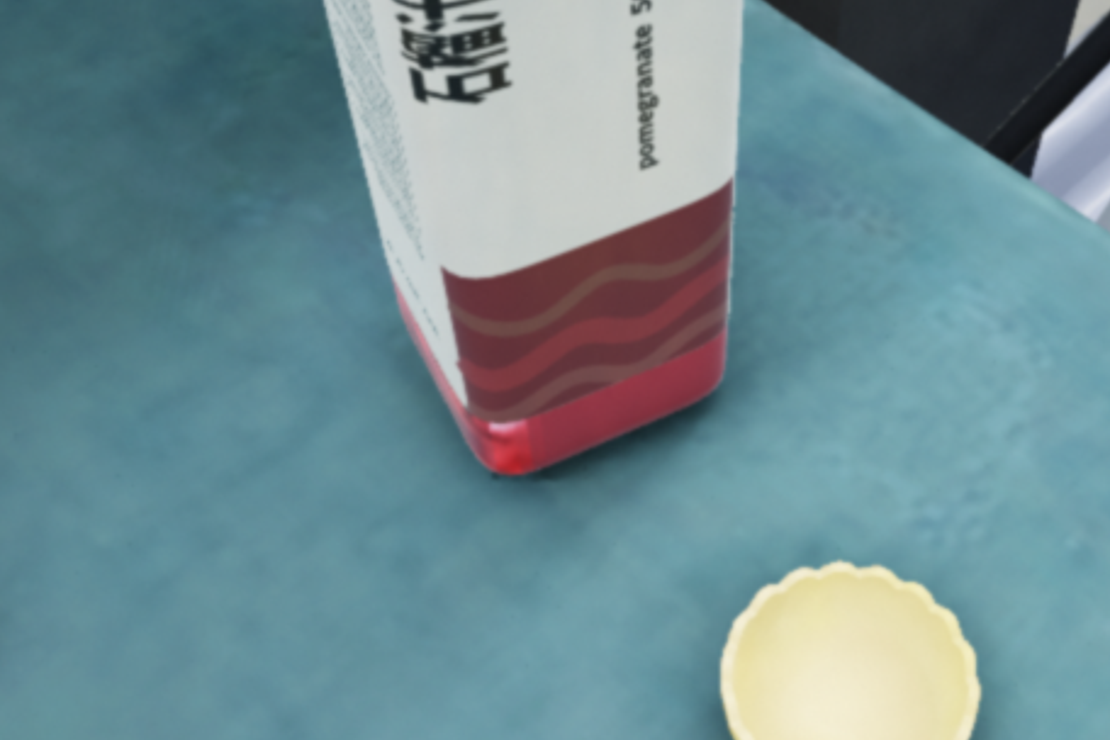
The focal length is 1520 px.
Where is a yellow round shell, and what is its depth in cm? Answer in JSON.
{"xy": [862, 648], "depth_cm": 29.7}
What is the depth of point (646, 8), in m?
0.231
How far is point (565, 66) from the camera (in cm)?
23.2
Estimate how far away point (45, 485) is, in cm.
31.7
